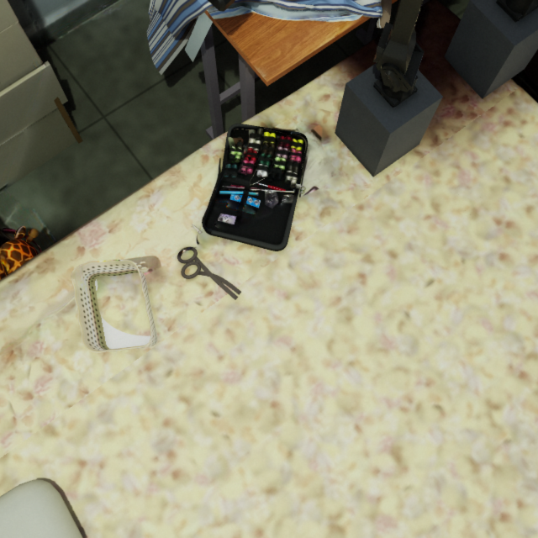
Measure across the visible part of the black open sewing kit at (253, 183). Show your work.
True span ≈ 17.5 cm
Edge pixels: (220, 173), (297, 196)
Span in the image = √((297 - 220)² + (196 - 173)²) = 80 px
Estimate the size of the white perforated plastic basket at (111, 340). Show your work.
True span ≈ 18.5 cm
Edge pixels: (106, 259), (121, 350)
Span in the image = √((121 - 106)² + (350 - 259)²) = 92 px
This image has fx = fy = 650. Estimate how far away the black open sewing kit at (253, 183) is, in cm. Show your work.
Depth = focal length · true span / span in the image = 650 · 17.5 / 80 = 142.2 cm
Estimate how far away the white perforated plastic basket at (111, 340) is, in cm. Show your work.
Depth = focal length · true span / span in the image = 650 · 18.5 / 92 = 130.7 cm
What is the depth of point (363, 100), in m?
1.31
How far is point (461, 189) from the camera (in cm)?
148.1
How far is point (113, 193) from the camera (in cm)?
208.9
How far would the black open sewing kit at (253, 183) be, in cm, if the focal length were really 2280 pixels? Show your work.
Depth = focal length · true span / span in the image = 2280 · 17.5 / 80 = 498.8 cm
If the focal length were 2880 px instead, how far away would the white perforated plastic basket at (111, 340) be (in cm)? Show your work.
Depth = focal length · true span / span in the image = 2880 · 18.5 / 92 = 579.1 cm
